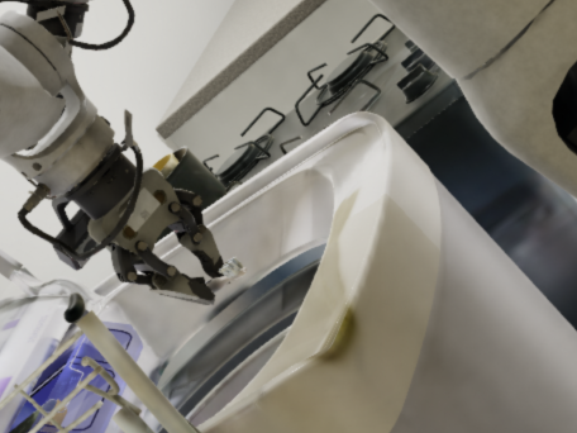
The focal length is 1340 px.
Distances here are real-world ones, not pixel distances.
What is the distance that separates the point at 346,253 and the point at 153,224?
0.534ft

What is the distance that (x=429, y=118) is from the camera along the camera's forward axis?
1587 mm

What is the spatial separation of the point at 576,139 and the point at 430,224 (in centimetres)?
22.2

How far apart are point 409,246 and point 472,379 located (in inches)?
4.82

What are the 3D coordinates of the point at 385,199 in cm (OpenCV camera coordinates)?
(8.1, -1.4, 113.2)

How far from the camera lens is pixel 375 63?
1.938m

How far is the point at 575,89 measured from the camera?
99.2 centimetres

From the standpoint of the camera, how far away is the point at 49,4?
1.304m

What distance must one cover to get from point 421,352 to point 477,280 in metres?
0.185

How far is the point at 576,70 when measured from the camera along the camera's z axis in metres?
0.990

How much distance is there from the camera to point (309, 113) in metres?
2.032

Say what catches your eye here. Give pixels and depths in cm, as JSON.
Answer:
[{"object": "white folded drying rack", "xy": [170, 422], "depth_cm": 89.9}, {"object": "white toothbrush", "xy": [232, 269], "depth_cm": 106.5}]

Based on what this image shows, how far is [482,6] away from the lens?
92.9 cm

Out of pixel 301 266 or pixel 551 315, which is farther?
pixel 301 266

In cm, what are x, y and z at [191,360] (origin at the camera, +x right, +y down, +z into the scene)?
(-10.7, 15.9, 148.1)

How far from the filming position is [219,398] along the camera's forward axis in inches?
56.73

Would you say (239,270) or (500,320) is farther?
(500,320)

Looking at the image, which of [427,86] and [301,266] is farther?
[427,86]
